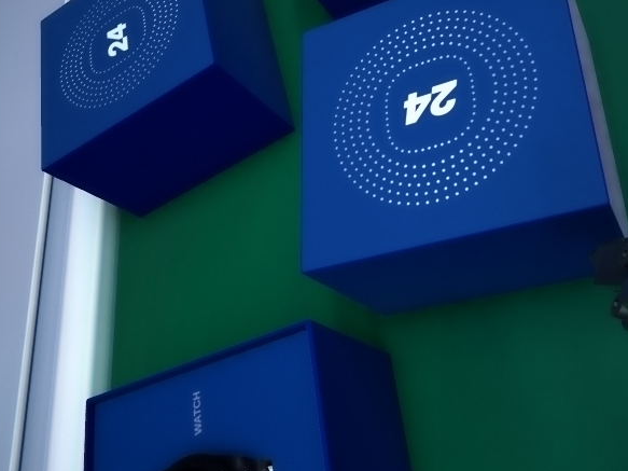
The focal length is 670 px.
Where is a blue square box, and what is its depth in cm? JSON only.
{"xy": [518, 183], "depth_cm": 24.6}
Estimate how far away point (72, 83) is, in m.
0.397
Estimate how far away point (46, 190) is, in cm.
48.5
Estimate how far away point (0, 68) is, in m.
0.590
